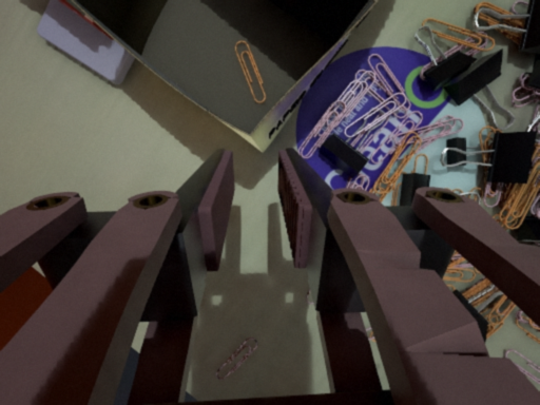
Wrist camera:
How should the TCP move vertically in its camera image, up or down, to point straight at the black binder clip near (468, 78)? Up
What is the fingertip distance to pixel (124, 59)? 15.5 centimeters
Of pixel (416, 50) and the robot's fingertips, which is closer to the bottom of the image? The robot's fingertips
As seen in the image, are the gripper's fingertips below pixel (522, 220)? No
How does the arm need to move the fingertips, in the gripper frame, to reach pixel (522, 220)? 17.6 centimeters to the right, 4.5 centimeters down and 2.3 centimeters forward
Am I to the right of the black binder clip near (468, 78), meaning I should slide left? No
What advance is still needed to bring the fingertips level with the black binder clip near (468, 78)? 6.3 centimeters
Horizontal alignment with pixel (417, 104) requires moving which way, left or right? Right
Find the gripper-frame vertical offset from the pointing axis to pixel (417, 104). 2.3 centimeters up
